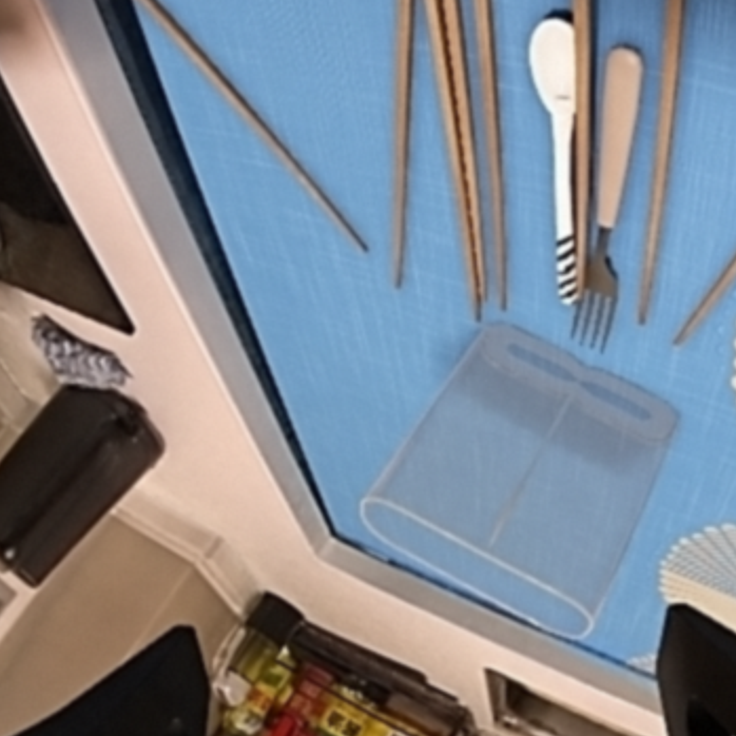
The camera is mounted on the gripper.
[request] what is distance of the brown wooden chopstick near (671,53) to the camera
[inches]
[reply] 10.9 inches.
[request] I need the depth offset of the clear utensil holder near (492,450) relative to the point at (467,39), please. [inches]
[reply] 3.2 inches.
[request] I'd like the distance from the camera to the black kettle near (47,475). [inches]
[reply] 31.0 inches.
